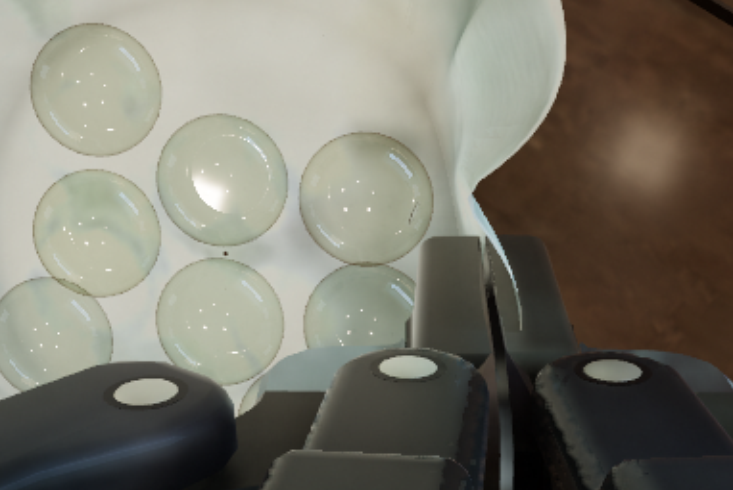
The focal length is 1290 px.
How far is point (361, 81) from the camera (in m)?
0.17
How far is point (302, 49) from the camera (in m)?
0.17
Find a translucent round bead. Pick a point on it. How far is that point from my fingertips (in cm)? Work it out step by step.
Where the fingertips would meet: at (480, 331), depth ≈ 14.2 cm
Translucent round bead: at (96, 243), depth ≈ 17.4 cm
Forward = object depth - fingertip depth = 17.4 - 14.2 = 3.2 cm
Right of the fingertips ≈ -5.0 cm
Down from the fingertips ≈ -0.8 cm
Straight-line distance = √(forward² + right² + down²) = √(3.2² + (-5.0)² + (-0.8)²) = 6.0 cm
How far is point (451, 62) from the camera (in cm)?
15.6
